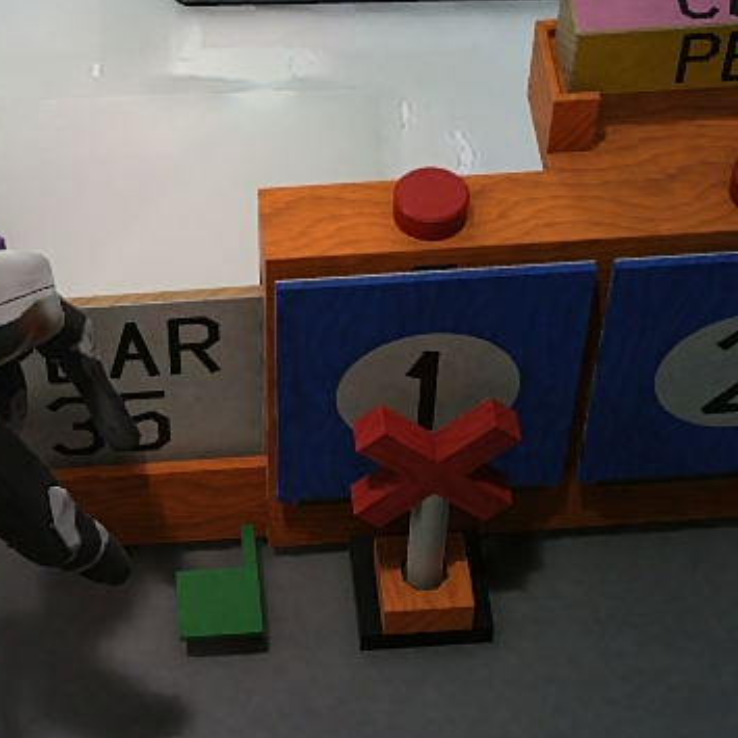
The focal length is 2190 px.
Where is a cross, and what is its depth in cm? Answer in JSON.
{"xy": [398, 483], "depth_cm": 73.4}
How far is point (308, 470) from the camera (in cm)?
77.0
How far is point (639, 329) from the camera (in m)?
0.719
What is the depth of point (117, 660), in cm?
79.7
